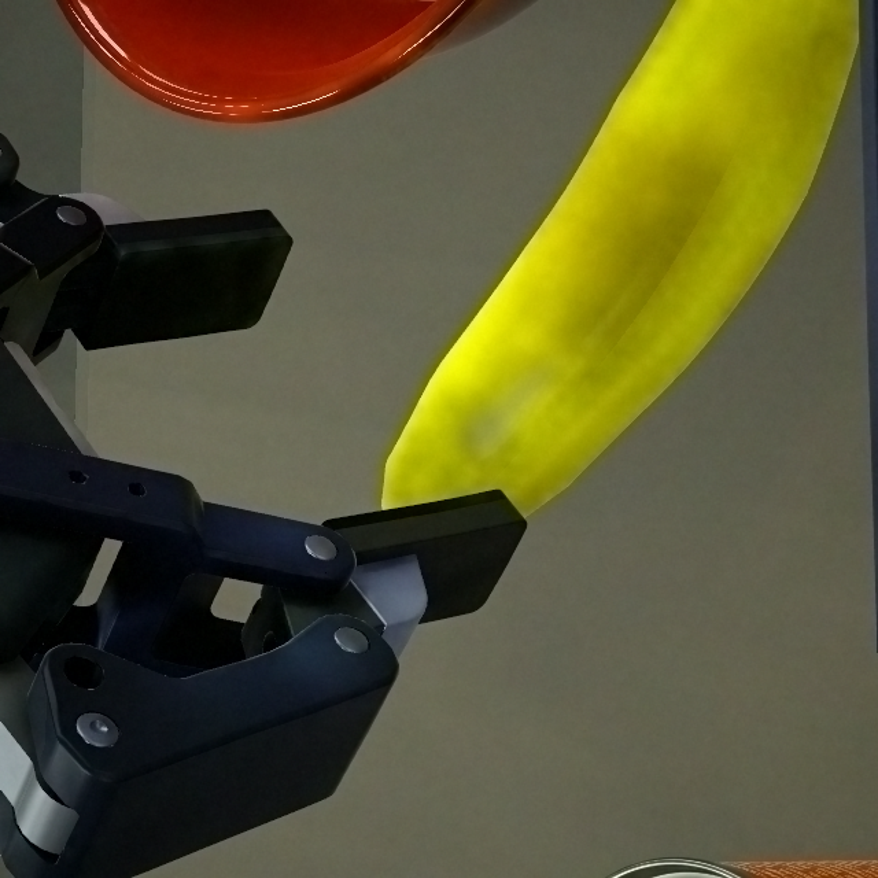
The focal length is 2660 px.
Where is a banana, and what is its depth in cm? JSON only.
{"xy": [734, 169], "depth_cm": 44.3}
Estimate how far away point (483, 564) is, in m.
0.42
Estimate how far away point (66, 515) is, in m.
0.38
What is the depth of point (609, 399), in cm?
46.3
